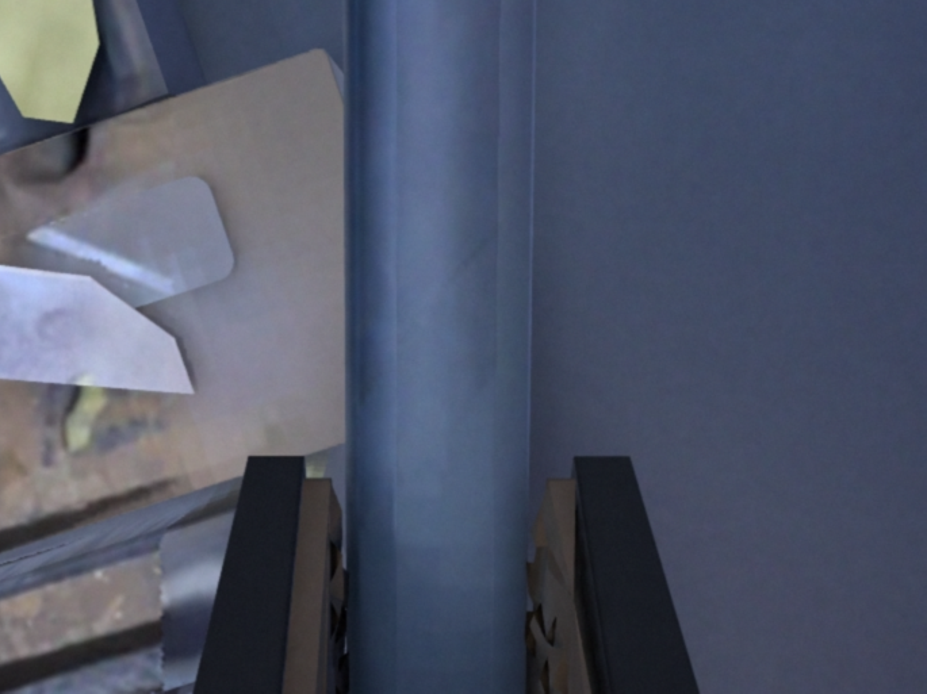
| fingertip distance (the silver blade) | 9.9 centimetres |
